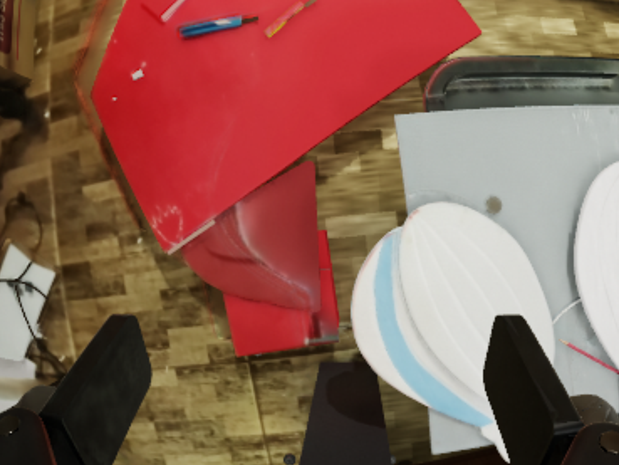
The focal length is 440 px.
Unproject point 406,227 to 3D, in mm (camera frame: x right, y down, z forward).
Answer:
(118, -6, 530)

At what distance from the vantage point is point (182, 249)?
958mm

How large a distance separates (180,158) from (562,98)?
0.753 m

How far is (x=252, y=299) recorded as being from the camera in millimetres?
948

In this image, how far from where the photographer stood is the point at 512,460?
7.7 cm

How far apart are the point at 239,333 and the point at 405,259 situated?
0.548m

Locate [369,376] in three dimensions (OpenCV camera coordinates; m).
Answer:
(0.129, 0.315, 0.925)

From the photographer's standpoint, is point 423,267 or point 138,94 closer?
point 423,267

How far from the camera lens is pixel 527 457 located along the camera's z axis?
6.9 centimetres

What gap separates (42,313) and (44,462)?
130.5cm

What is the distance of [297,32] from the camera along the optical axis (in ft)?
2.942

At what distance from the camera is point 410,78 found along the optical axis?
2.885ft

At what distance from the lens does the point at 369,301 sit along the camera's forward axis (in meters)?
0.546

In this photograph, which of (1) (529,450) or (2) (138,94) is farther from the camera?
(2) (138,94)

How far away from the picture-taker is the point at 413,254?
531 millimetres

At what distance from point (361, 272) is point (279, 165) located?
42.9cm

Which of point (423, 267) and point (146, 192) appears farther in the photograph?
point (146, 192)
